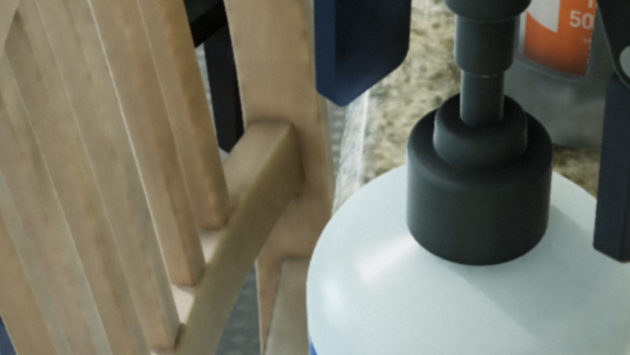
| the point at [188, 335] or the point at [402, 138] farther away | point at [188, 335] |
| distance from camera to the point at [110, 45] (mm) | 676 |
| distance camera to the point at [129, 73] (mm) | 685 |
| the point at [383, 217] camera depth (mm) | 284 |
